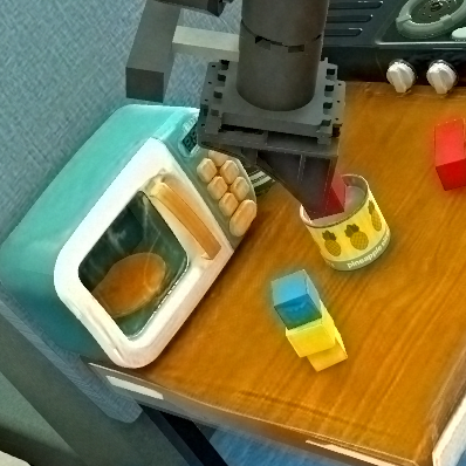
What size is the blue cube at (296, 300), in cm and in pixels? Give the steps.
True span ≈ 4.0 cm
Edges: (286, 275), (305, 324)
Apparent span = √((305 - 286)² + (324 - 275)²) = 53 px
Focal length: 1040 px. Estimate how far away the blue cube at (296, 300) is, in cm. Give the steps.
Depth = focal length × true span / apparent span = 1040 × 4.0 / 53 = 78.5 cm
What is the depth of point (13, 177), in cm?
91.1
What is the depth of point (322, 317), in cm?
80.7
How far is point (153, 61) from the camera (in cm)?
68.4
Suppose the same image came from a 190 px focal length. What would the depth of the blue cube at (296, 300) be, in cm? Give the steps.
Depth = focal length × true span / apparent span = 190 × 4.0 / 53 = 14.3 cm
